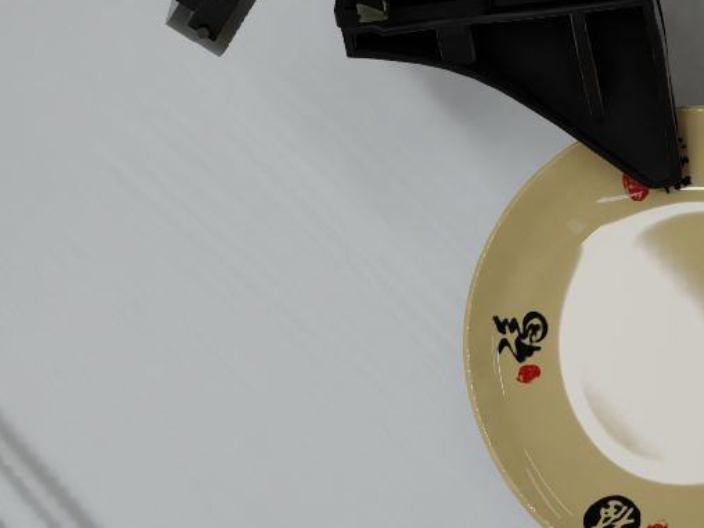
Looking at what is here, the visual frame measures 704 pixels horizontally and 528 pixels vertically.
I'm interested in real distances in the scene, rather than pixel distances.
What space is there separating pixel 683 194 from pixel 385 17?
5.20 inches

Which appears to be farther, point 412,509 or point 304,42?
point 304,42

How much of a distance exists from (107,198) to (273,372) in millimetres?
105

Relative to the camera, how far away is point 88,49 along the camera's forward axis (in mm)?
1252

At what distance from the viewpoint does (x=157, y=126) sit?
1.229m

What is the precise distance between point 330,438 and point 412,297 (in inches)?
2.38

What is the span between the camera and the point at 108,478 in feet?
3.879

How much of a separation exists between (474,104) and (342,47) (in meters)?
0.061

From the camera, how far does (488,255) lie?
1070 mm

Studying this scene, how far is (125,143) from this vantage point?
1231 millimetres

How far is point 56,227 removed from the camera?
1228 millimetres

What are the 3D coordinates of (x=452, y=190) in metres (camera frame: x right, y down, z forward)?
(0.037, -0.027, 1.178)

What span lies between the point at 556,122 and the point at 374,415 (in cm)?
15.8

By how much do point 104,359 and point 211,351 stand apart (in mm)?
43

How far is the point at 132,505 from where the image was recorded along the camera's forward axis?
1175 mm

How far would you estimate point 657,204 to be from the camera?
3.518 feet

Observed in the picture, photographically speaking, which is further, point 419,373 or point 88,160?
point 88,160

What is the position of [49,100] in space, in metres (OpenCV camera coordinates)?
(-0.119, -0.064, 1.249)

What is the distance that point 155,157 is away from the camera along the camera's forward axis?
4.017ft

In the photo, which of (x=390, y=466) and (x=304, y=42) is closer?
(x=390, y=466)

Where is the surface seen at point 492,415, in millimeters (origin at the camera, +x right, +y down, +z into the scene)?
(47, 51, 1063)
